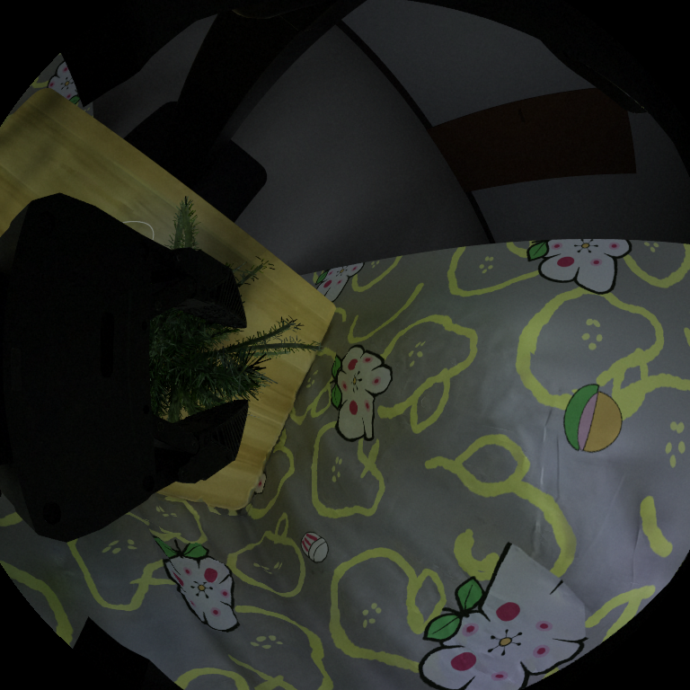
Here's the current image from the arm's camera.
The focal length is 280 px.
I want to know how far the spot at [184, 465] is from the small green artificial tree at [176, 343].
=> That's roughly 15.0 cm.
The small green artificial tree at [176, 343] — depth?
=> 21.5 cm, roughly.
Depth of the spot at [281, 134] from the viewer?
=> It's about 129.3 cm away.
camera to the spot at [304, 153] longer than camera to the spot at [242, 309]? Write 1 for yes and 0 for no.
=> 1
